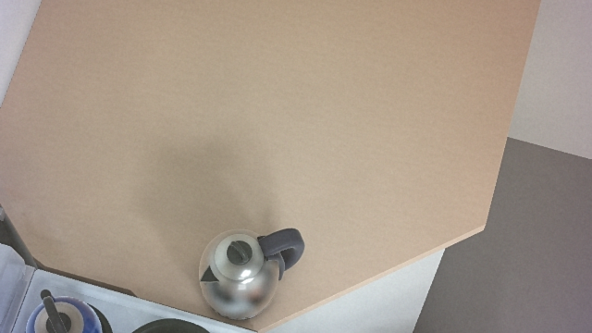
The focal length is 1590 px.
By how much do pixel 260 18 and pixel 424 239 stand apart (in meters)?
0.654

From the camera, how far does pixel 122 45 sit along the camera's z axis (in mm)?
3681

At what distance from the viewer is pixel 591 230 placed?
453.1 centimetres

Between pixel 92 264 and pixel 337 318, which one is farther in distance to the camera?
pixel 337 318

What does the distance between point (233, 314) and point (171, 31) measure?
2.351ft

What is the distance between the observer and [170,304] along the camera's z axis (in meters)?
3.452

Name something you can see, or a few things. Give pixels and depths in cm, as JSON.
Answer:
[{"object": "silver kettle", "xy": [260, 288], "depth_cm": 330.4}]

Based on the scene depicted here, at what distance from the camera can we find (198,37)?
12.128 ft

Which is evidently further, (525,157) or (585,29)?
(525,157)

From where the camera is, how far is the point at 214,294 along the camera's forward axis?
3.325 m

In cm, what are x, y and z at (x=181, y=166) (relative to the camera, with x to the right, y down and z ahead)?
(-25.6, 0.1, 357.4)

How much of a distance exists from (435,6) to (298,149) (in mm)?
490

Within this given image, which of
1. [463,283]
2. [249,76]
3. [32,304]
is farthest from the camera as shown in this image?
[463,283]

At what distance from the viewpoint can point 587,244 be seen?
4.515 m

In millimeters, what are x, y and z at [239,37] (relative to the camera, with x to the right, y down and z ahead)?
(-132, -299, 3701)

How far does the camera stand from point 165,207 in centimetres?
353.6

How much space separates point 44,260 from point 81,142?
0.287 meters

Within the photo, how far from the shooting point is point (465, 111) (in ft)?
11.987
